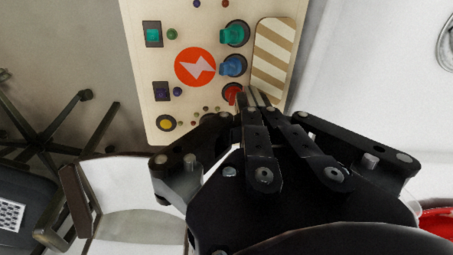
Query: up or down in the cam view to aim at pixel (450, 184)
Result: down
Query: State the lateral offset of pixel (450, 184) with respect to the gripper tips. Measure in inches.
Result: right: 13.7
